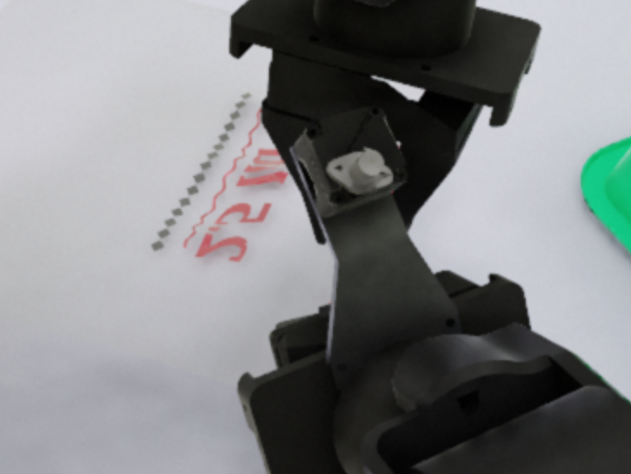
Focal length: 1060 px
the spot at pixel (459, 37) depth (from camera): 37 centimetres
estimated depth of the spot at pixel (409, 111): 37 centimetres
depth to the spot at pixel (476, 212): 56 centimetres
